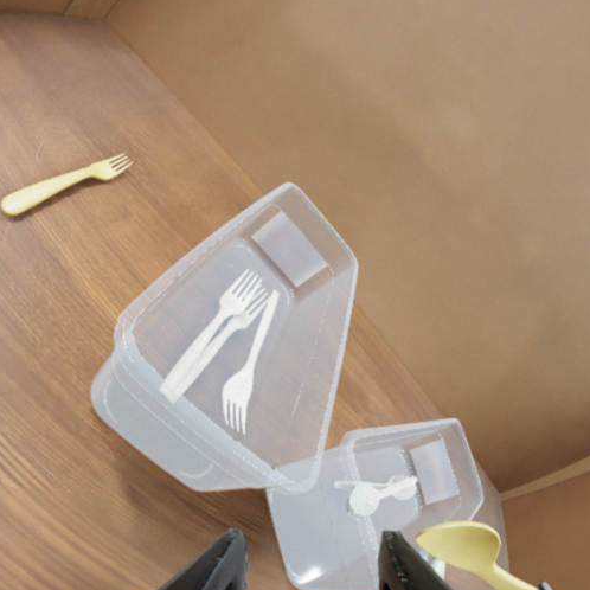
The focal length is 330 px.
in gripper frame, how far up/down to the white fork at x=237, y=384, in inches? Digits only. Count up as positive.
-1.3
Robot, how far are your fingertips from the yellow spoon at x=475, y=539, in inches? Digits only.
3.6
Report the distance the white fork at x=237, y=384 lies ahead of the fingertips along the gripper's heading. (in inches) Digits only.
7.9
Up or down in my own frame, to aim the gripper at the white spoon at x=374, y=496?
down
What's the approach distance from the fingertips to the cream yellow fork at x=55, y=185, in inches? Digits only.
6.1
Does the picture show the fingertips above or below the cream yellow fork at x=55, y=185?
below
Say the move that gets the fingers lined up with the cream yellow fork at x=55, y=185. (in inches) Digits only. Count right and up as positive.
(-8.6, 5.8)
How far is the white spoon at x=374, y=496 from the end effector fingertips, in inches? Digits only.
11.7
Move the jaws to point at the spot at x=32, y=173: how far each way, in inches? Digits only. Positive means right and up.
(-9.7, 6.4)
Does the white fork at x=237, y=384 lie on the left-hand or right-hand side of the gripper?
left
